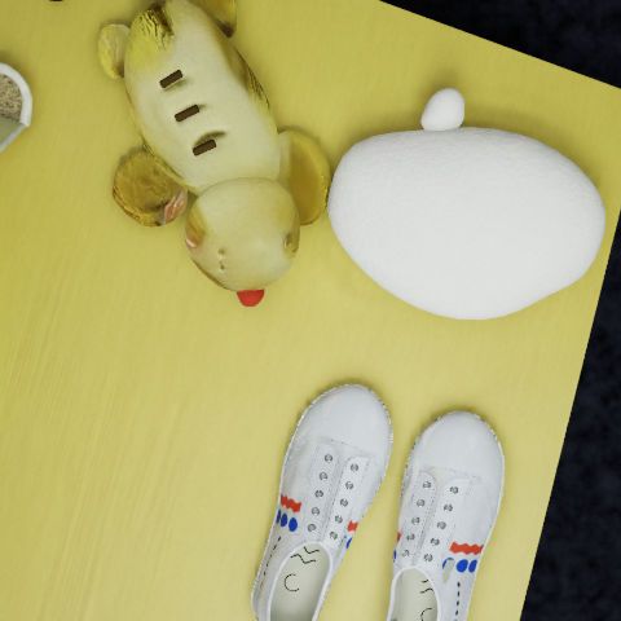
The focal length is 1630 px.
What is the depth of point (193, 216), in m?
1.45
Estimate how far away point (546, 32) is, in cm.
230.0
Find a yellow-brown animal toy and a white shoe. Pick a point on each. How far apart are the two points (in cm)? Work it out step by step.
Yellow-brown animal toy: at (214, 88), depth: about 146.0 cm
White shoe: at (352, 459), depth: about 146.3 cm
Offset in the image plane: about 35.6 cm
Depth offset = 146.3 - 146.0 = 0.3 cm
Total distance = sqrt(offset in the image plane^2 + depth offset^2) = sqrt(35.6^2 + 0.3^2) = 35.6 cm
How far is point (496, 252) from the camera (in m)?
1.44
